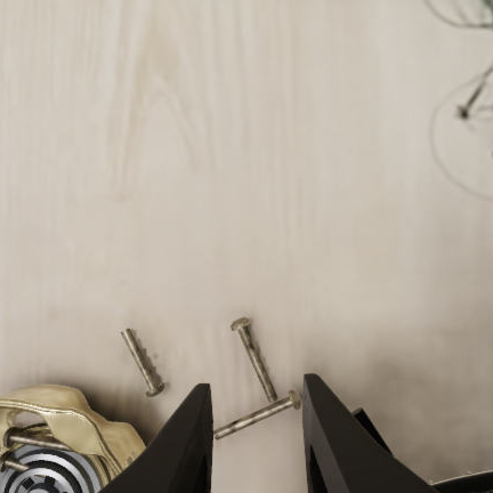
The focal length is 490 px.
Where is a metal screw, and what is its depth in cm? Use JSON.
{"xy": [241, 323], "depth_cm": 17.4}
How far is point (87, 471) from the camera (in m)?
0.182
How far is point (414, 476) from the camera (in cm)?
6.4
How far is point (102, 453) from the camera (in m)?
0.152
